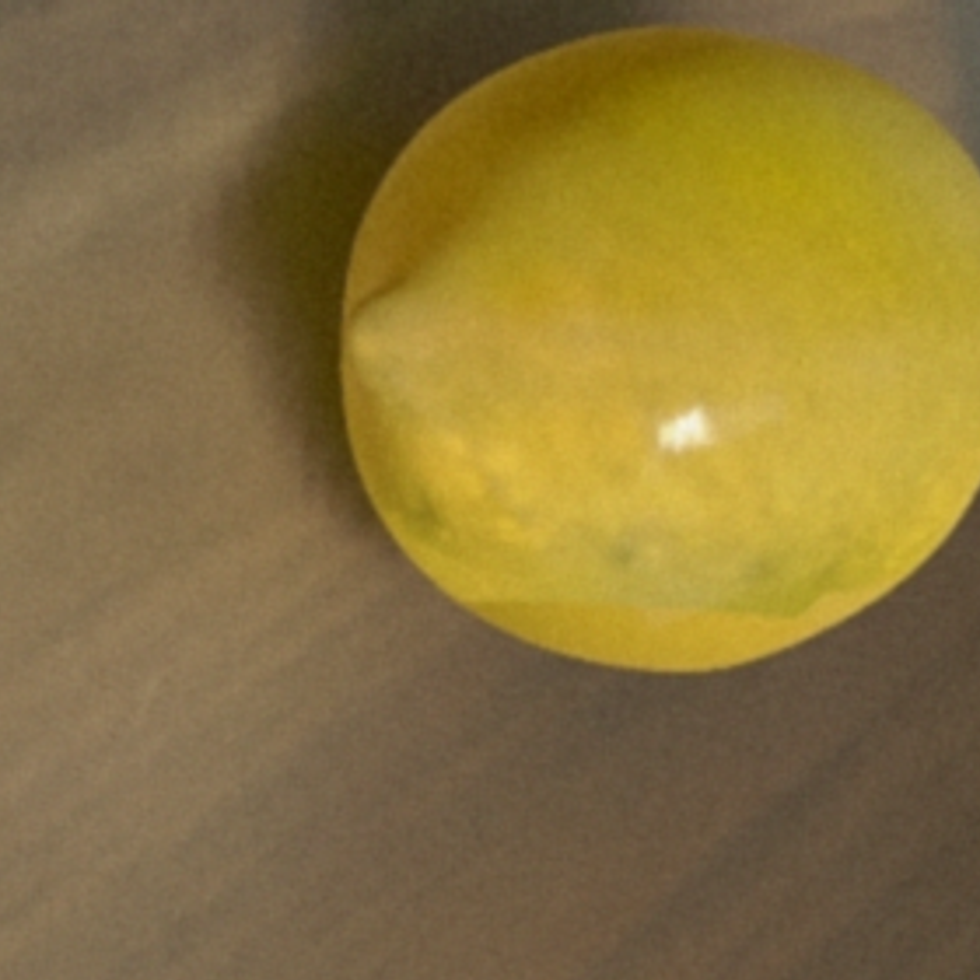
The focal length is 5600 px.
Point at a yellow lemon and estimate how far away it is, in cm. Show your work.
Pixel: (558, 362)
Edge pixels: (680, 28), (680, 671)
Apparent span = 671 - 28 = 643 px
Physical span ~ 6.1 cm
Depth = focal length * physical span / apparent span = 5600 * 6.1 / 643 = 53.1 cm
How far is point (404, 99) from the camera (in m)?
0.559
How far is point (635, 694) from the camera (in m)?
0.595
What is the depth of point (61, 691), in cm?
51.6
